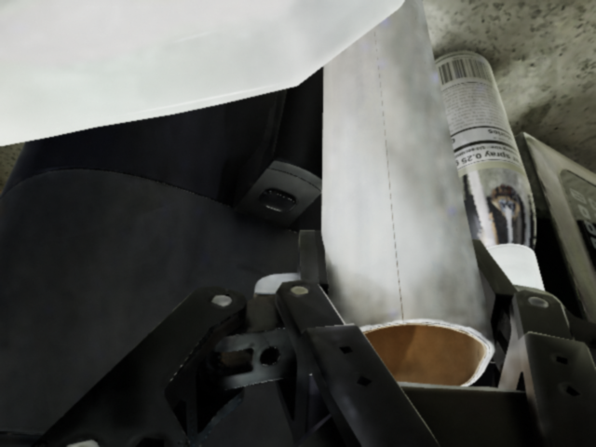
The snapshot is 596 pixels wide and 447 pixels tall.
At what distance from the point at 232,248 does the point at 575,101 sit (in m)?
0.31

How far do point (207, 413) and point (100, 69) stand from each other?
7.8 centimetres

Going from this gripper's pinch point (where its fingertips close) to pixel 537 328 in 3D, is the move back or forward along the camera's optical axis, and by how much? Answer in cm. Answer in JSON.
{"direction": "back", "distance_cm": 5.9}

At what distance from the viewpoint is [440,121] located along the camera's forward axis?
17.0cm

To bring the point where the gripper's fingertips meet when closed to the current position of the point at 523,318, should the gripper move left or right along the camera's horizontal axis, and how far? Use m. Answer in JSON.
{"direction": "right", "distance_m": 0.022}

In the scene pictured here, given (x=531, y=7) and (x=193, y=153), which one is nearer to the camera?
(x=193, y=153)

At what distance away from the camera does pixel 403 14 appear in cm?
20.7

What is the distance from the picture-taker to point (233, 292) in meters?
0.12

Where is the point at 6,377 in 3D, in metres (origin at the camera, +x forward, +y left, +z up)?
(0.200, 0.112, -0.060)

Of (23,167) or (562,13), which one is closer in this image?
(23,167)

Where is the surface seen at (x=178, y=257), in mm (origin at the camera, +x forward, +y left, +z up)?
(250, 58, -16)

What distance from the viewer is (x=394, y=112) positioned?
0.17 m

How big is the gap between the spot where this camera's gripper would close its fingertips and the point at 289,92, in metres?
0.13

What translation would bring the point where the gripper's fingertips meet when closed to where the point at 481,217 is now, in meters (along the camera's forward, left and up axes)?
(0.115, -0.073, 0.016)

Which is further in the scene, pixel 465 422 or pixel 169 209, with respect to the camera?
pixel 169 209

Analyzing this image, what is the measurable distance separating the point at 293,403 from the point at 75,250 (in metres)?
0.15

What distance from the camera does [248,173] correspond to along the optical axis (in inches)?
11.02

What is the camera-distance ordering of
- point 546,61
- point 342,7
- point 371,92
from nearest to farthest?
point 342,7
point 371,92
point 546,61

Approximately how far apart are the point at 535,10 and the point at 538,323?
30.9 cm

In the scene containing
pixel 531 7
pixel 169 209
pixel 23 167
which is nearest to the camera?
pixel 169 209

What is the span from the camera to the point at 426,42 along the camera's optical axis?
7.92 inches

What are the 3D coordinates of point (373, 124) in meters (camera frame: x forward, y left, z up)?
(0.164, -0.024, 0.031)

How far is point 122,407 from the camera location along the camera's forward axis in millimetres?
86

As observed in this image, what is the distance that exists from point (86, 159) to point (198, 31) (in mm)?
218

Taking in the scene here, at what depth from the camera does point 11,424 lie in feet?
0.62

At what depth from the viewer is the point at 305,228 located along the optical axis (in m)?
0.30
